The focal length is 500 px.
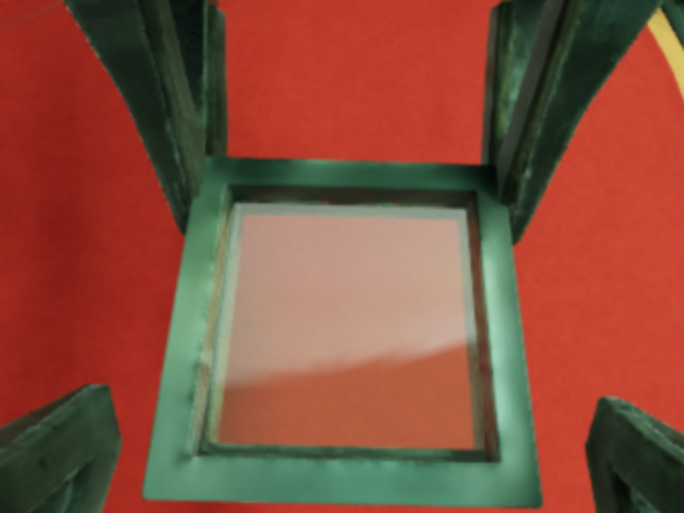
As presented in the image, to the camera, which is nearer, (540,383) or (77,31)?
(540,383)

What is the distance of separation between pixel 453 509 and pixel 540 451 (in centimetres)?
4.7

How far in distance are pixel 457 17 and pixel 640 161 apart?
146 mm

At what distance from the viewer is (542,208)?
10.59 inches

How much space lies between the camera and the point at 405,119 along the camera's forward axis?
0.290 m

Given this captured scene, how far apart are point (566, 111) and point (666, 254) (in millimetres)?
216

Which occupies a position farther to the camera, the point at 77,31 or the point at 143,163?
the point at 77,31

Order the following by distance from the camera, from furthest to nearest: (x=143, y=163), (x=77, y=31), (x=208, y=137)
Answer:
1. (x=77, y=31)
2. (x=143, y=163)
3. (x=208, y=137)

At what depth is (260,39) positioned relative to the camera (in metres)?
0.311

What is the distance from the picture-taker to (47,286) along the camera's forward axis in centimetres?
25.1

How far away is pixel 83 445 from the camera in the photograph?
82mm

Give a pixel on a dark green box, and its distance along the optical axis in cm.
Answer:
[389,274], 11.0 cm

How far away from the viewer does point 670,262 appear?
259 millimetres

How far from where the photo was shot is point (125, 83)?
9.1 centimetres

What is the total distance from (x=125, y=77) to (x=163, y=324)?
0.569 ft

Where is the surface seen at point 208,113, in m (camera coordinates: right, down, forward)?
(-0.032, -0.034, 0.118)

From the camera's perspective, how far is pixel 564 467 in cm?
22.2

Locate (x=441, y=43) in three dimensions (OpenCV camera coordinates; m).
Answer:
(0.064, -0.137, 0.312)
